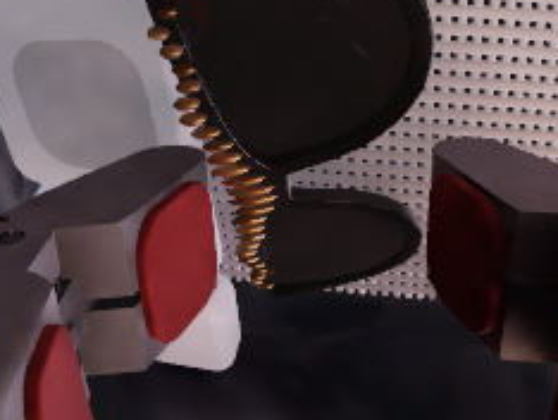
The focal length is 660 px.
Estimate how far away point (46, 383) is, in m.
0.078
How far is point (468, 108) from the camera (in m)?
0.180
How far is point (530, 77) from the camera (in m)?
0.168
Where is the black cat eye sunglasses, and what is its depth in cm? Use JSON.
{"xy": [346, 32], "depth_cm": 11.8}
